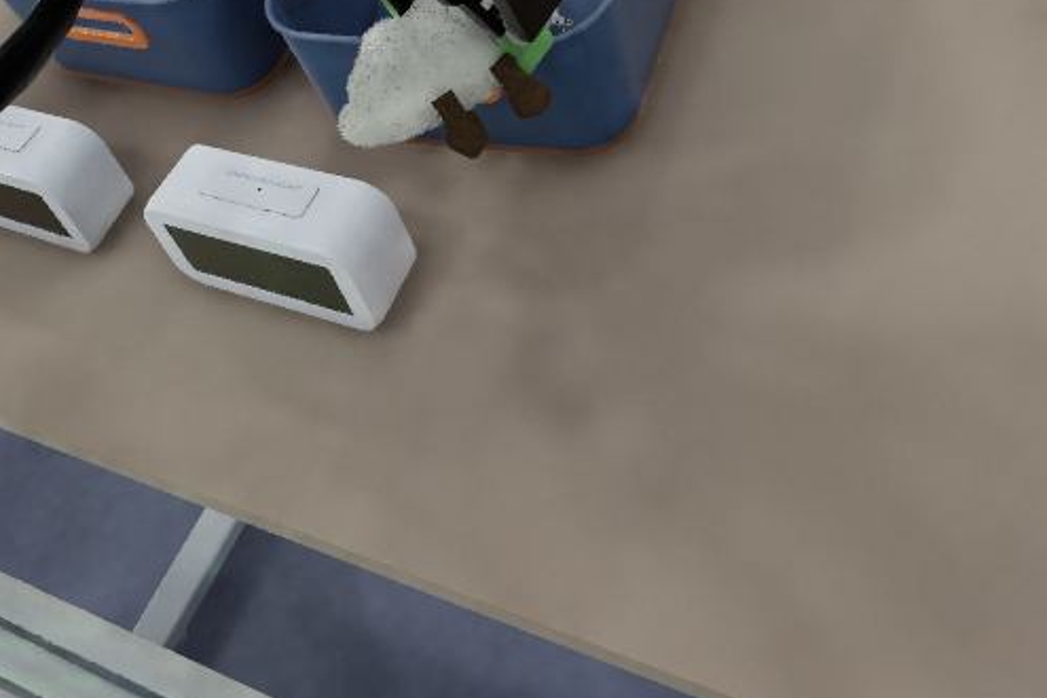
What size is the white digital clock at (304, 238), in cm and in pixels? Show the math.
True span ~ 14.1 cm
Endpoints: (152, 194), (410, 269)
Span in the image = sqrt((410 - 152)**2 + (269 - 194)**2) = 269 px
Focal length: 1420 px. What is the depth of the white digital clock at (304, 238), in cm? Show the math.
Distance = focal length * true span / span in the image = 1420 * 14.1 / 269 = 74.4 cm
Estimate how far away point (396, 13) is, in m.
0.684
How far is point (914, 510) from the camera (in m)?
0.579
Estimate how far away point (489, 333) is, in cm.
70.6
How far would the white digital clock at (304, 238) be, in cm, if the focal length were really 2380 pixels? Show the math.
Distance = focal length * true span / span in the image = 2380 * 14.1 / 269 = 124.8 cm
